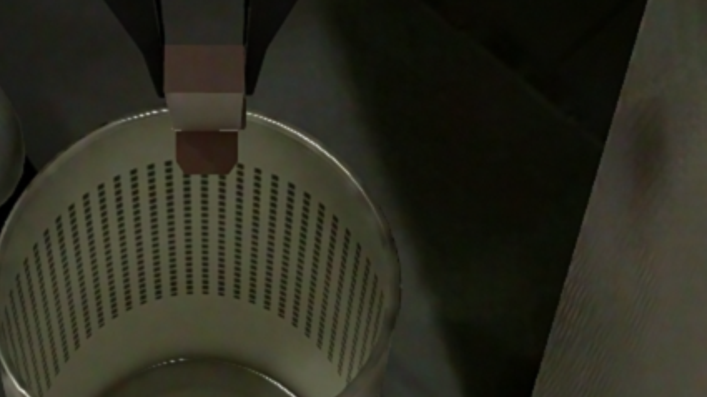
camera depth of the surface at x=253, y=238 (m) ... 1.36
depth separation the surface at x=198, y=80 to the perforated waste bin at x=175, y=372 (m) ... 0.57
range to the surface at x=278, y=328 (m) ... 1.44
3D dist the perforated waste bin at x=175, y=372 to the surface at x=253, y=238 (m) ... 0.17
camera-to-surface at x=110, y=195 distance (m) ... 1.30
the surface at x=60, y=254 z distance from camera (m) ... 1.31
